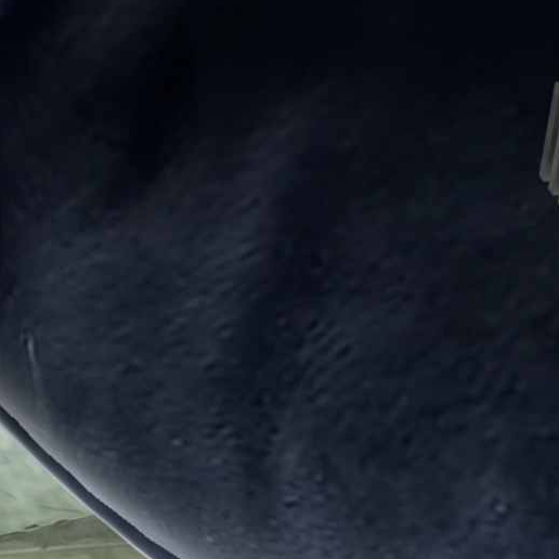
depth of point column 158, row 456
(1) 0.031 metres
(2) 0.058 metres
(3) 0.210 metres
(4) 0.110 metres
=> (3) 0.210 metres
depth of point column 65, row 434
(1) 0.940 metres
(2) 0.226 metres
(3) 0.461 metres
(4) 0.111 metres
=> (2) 0.226 metres
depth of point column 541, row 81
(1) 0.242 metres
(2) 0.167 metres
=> (2) 0.167 metres
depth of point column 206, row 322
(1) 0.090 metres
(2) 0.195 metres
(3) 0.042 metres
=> (2) 0.195 metres
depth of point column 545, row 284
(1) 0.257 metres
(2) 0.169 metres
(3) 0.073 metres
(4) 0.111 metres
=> (2) 0.169 metres
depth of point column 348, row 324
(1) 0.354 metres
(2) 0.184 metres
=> (2) 0.184 metres
